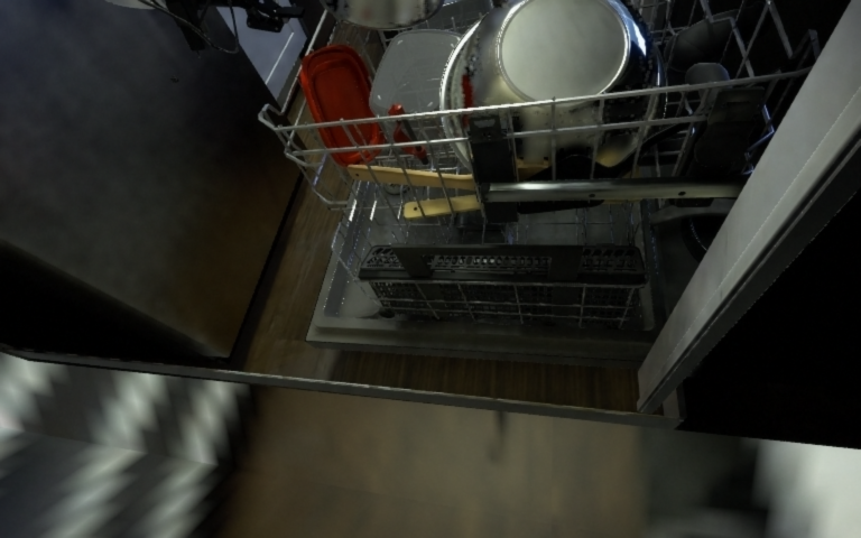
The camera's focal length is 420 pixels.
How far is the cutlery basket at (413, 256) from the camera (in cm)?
67.2
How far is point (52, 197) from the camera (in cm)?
69.9
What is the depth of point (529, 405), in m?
0.839
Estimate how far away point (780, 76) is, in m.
0.326
